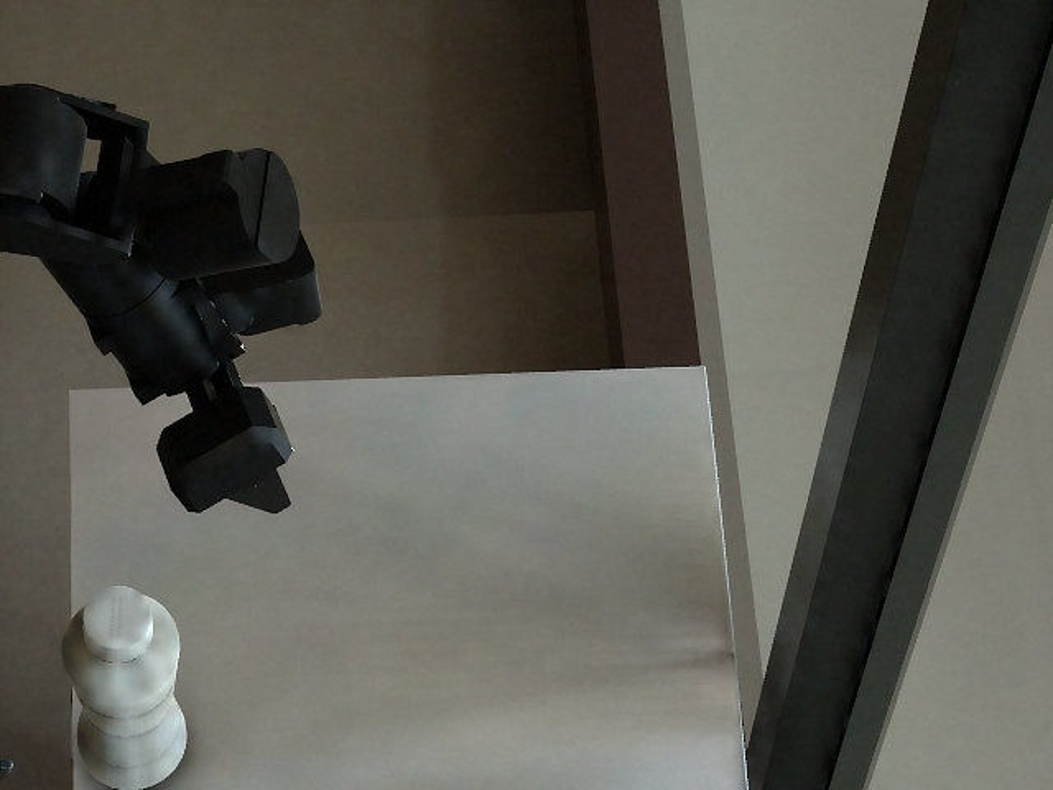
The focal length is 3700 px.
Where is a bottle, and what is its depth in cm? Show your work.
Position in the image: (142, 748)
Opposite edges: (80, 702), (174, 686)
Span in the image = √((174 - 80)² + (702 - 686)²) = 95 px
Physical span ≈ 5.5 cm
Depth = focal length × physical span / span in the image = 3700 × 5.5 / 95 = 214.2 cm
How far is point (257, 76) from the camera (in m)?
3.30
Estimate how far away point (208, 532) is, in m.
2.27
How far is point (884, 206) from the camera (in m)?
1.78
